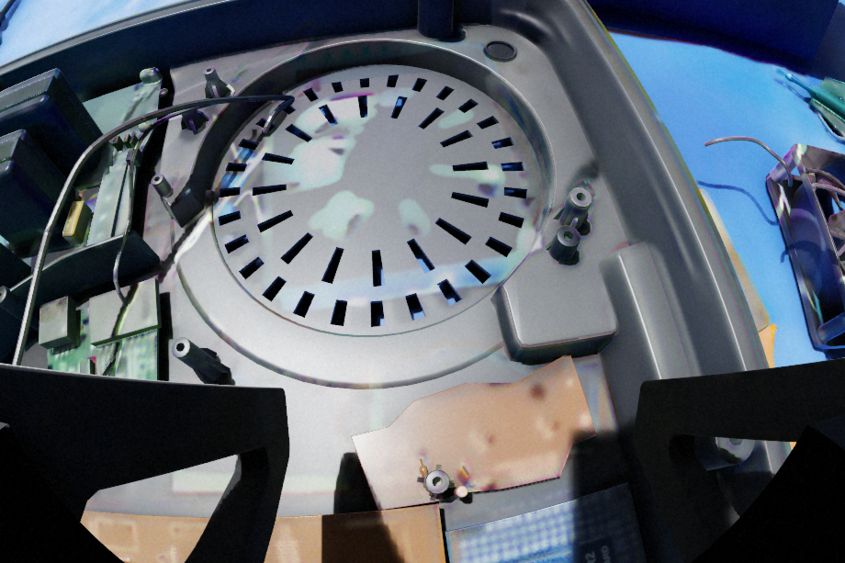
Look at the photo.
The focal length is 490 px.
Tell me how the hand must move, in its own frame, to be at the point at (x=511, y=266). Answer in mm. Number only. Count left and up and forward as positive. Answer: -19, 23, 57
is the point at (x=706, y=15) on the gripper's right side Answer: Yes
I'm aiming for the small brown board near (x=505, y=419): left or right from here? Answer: right
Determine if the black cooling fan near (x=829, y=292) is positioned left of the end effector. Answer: No
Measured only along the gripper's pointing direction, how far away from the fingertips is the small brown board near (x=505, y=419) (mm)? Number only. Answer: 29
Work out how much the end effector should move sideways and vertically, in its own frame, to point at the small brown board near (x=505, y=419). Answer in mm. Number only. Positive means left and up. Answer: -13, -13
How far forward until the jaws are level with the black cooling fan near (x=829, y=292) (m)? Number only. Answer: 0.046
